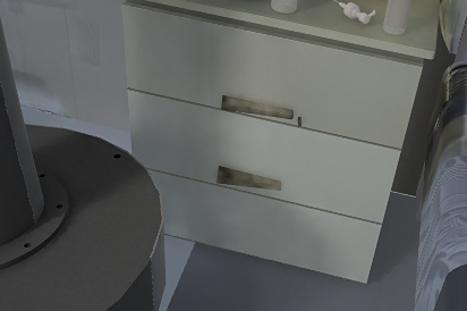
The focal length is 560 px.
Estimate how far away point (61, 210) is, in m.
0.844
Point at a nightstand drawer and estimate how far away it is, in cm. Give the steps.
Position in the image: (212, 141)
Endpoints: (129, 117), (393, 179)
Apparent size = sqrt((393 - 129)**2 + (179 - 117)**2) = 271 px
Real size ~ 54.8 cm
Distance = focal length * real size / apparent size = 560 * 54.8 / 271 = 113.2 cm
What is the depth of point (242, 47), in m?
1.007
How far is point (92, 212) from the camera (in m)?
0.863
